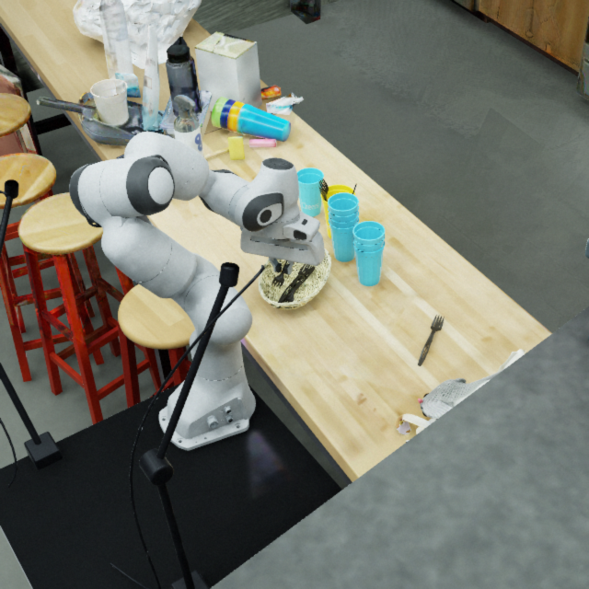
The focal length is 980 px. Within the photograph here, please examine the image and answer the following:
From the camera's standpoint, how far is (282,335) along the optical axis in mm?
2275

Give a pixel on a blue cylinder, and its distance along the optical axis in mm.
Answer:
(277, 131), 2860 mm

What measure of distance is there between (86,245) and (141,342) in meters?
0.474

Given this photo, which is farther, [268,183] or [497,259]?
[497,259]

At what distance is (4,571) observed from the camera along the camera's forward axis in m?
2.969

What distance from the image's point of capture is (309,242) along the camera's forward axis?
221.5 cm

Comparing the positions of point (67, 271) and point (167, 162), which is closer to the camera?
point (167, 162)

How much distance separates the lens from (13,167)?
3203mm

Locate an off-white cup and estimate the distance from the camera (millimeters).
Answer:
(110,108), 2972 millimeters

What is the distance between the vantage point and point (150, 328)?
102.49 inches

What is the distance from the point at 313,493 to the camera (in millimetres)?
2056

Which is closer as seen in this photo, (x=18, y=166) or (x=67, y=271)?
(x=67, y=271)

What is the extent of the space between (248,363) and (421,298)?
1.338 meters

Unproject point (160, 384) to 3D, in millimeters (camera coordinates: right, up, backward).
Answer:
(-474, -318, -3456)

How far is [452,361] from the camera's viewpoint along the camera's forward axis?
7.158 feet

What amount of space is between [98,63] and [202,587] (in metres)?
2.058

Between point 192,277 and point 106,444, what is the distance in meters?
0.506

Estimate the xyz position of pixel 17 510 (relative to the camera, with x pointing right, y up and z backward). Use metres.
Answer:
(-0.586, -0.455, -2.060)

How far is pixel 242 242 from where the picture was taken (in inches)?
90.39
